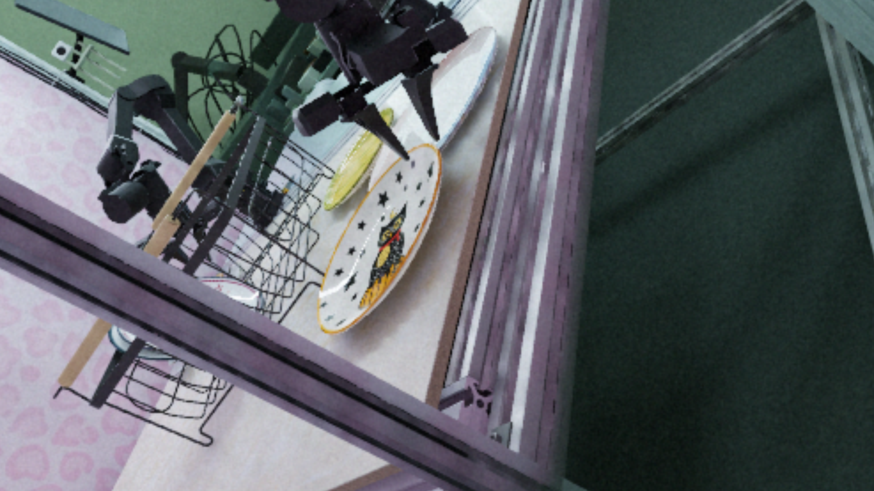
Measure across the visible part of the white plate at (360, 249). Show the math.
Real size ~ 21.4 cm
Opposite edges: (328, 332), (435, 145)
Apparent size = sqrt((435 - 328)**2 + (332 - 145)**2) = 215 px
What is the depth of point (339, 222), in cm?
103.7
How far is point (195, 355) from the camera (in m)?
0.386
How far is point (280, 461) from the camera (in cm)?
70.5
